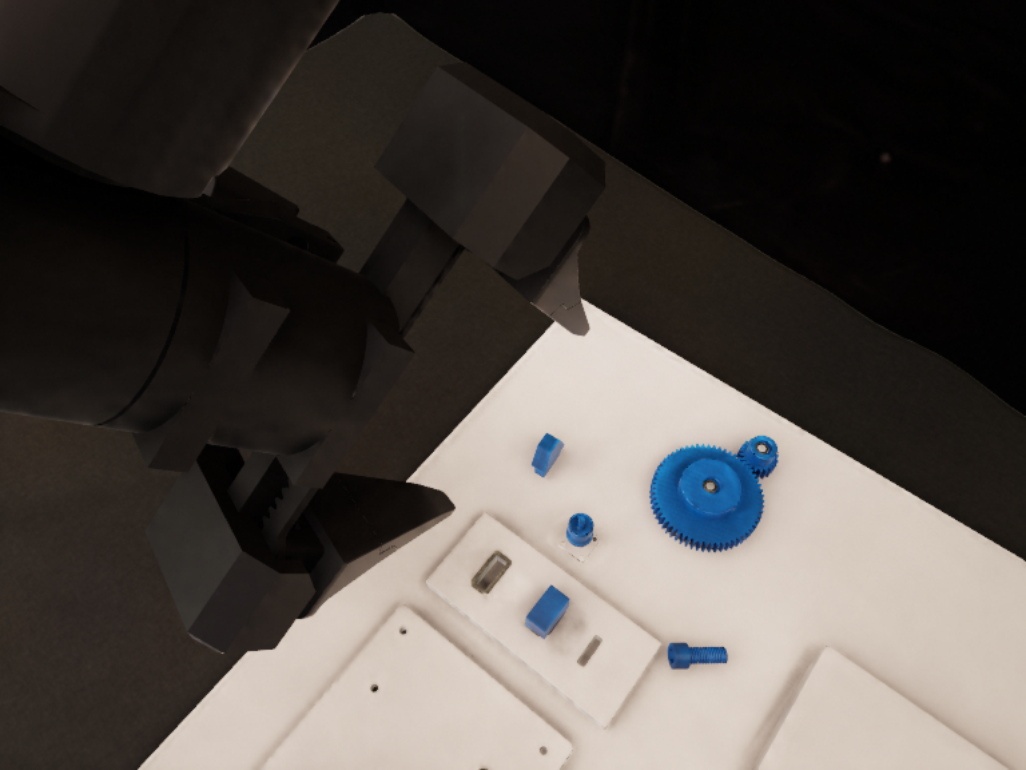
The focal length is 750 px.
Need depth of the blue round disc at 703,518 from the camera.
A: 175.5 cm
B: 85.1 cm
C: 41.3 cm
D: 361.8 cm
C
how far between the blue round disc at 703,518 and the blue block at 544,618
A: 10.6 cm
B: 5.5 cm
A
Tell me if the blue round disc at 703,518 would slide into a 10 cm opening without touching the sides.
A: No
B: Yes
B
